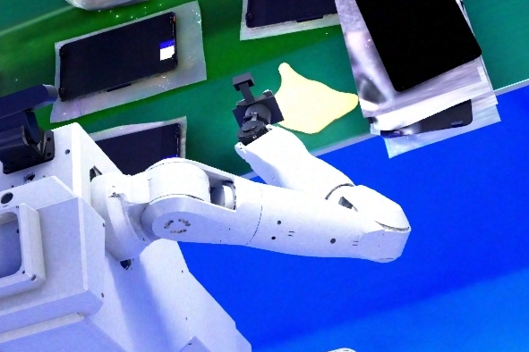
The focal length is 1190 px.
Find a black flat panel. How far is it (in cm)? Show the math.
Pixel: (132, 51)
Opposite edges: (60, 76), (176, 40)
Apparent size = √((176 − 60)² + (76 − 40)²) = 121 px
Actual size ≈ 33.7 cm
Distance from the camera = focal length × actual size ÷ apparent size = 1190 × 33.7 ÷ 121 = 331.4 cm
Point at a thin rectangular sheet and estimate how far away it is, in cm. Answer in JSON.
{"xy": [113, 131], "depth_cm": 297.3}
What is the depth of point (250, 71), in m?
2.981
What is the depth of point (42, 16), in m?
3.357
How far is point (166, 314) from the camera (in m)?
2.210
